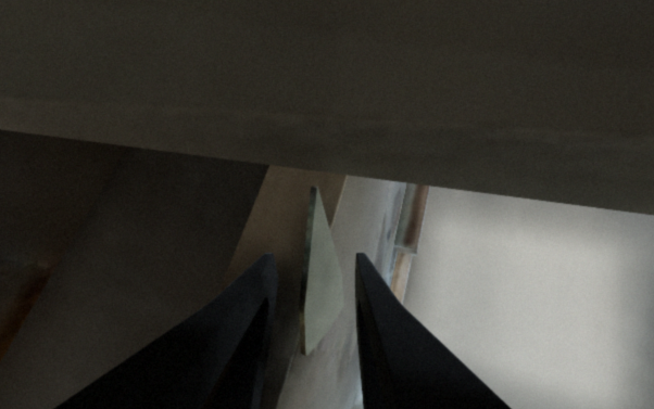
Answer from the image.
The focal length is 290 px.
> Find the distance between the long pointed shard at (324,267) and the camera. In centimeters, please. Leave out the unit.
10.2
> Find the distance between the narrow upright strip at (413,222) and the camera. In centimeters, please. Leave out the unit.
29.9
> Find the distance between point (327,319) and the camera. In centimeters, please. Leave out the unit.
11.5
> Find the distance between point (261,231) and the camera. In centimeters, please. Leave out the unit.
11.9
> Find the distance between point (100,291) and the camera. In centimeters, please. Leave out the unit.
51.3
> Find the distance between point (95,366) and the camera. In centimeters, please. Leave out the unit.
45.3
